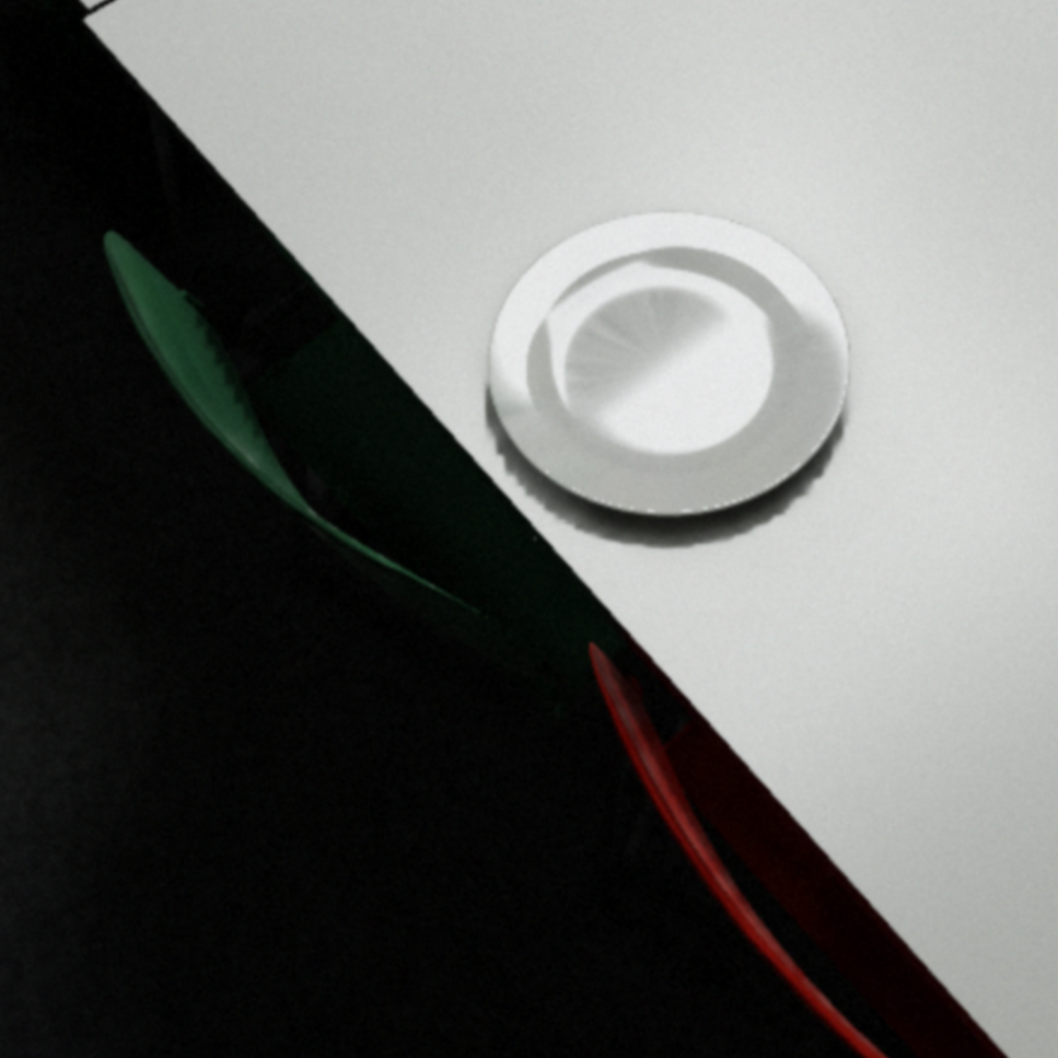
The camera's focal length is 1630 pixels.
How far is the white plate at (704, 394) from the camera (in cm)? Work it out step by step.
Actual span ≈ 26.1 cm
Opposite edges: (488, 363), (850, 363)
Span in the image = 850 - 488 = 362 px
Depth = focal length · actual span / span in the image = 1630 · 26.1 / 362 = 117.5 cm
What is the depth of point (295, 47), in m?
1.39
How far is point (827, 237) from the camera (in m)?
1.25
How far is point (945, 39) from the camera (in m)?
1.34
